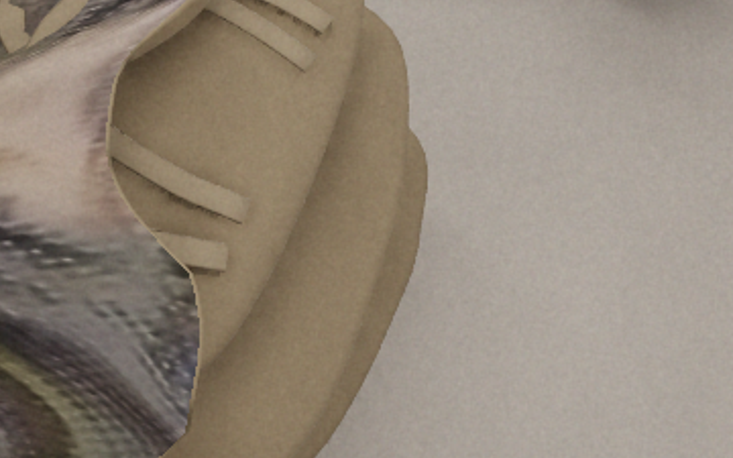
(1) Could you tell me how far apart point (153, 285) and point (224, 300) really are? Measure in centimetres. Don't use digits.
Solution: Seven centimetres
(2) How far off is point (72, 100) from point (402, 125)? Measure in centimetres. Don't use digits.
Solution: Twenty-eight centimetres
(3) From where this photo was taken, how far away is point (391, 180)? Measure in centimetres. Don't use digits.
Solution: Sixty-five centimetres
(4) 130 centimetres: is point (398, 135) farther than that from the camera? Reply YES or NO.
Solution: NO
